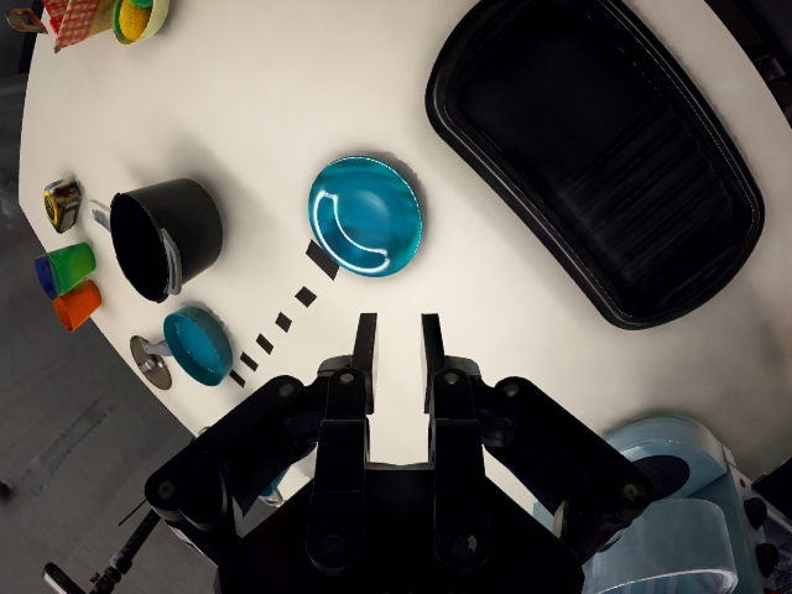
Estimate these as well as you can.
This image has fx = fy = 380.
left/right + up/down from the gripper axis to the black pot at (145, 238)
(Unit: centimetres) 28.9 cm to the left, then 3.0 cm down.
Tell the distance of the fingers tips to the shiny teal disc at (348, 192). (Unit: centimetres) 17.8 cm.
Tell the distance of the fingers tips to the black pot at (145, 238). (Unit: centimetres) 36.6 cm.
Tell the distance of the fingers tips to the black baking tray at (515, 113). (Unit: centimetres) 18.0 cm.
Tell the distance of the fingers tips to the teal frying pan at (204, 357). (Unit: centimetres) 42.9 cm.
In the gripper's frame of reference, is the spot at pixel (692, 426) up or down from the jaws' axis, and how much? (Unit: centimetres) 14.8 cm down.
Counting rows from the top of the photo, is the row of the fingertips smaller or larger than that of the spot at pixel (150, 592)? Smaller.
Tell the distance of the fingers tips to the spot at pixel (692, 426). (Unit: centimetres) 32.0 cm.
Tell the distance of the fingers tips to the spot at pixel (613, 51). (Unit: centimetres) 23.3 cm.
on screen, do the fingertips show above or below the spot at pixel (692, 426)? Above.
